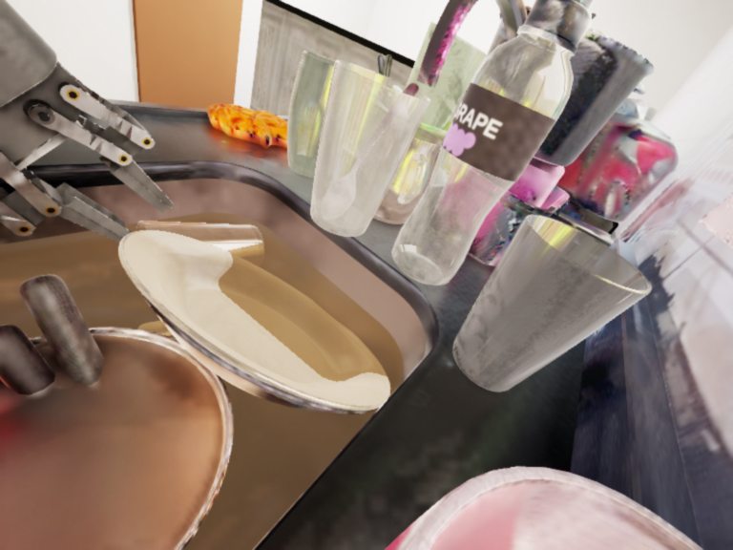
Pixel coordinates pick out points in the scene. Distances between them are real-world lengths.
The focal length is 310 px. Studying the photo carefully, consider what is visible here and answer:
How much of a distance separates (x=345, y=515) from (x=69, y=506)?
11.3 centimetres

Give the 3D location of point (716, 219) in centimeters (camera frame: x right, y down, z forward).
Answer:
(13.0, -2.1, 11.7)

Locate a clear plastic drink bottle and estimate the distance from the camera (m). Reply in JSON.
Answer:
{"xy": [495, 149], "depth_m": 0.216}

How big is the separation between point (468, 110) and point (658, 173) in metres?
0.522

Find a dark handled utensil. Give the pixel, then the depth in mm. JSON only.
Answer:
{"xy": [49, 290], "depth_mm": 157}

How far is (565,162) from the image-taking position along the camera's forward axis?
12.09 inches

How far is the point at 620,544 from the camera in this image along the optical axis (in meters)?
0.065

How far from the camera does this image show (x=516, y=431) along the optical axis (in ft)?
0.654

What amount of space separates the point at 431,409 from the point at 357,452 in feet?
0.185

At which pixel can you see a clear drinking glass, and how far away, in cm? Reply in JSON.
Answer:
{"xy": [357, 181], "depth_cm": 26.8}

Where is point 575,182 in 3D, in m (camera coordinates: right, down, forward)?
(0.381, -0.168, 0.575)

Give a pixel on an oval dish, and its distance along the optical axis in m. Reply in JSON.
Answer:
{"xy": [179, 288], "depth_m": 0.234}

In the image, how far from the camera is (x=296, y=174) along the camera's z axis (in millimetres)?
388

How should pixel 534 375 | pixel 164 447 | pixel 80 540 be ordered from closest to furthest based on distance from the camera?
1. pixel 80 540
2. pixel 164 447
3. pixel 534 375

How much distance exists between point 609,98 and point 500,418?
27.6 cm

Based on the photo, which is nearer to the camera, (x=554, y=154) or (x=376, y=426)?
(x=376, y=426)

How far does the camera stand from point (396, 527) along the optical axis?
0.136 metres

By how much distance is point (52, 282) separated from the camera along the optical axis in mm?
159

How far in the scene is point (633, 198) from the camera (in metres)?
0.554

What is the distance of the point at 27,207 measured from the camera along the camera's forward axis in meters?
0.208

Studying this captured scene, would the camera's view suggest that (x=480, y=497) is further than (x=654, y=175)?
No
